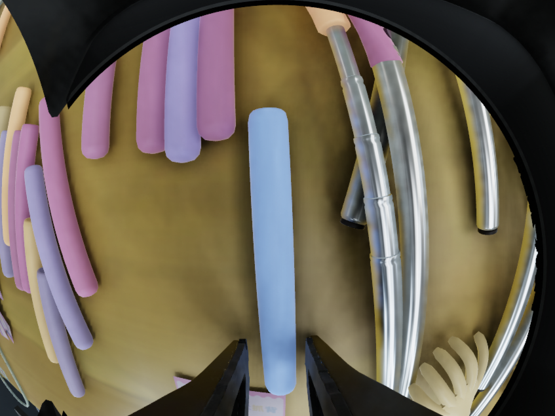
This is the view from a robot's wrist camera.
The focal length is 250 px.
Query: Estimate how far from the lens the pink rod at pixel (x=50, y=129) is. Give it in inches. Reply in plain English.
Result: Seen from the camera, the pink rod at pixel (x=50, y=129) lies at a depth of 3.4 in.
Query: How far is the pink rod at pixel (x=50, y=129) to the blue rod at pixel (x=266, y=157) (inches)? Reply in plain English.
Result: The real-world distance between the pink rod at pixel (x=50, y=129) and the blue rod at pixel (x=266, y=157) is approximately 4.5 in.
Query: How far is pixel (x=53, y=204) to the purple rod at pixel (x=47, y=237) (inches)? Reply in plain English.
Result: As the crow flies, pixel (x=53, y=204) to the purple rod at pixel (x=47, y=237) is 1.0 in.
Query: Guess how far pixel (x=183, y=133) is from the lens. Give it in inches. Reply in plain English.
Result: Pixel (x=183, y=133) sits 3.0 in from the camera.
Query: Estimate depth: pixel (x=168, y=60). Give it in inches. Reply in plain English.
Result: The depth of pixel (x=168, y=60) is 2.9 in.
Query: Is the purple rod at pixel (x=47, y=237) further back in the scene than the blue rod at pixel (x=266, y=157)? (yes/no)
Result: yes
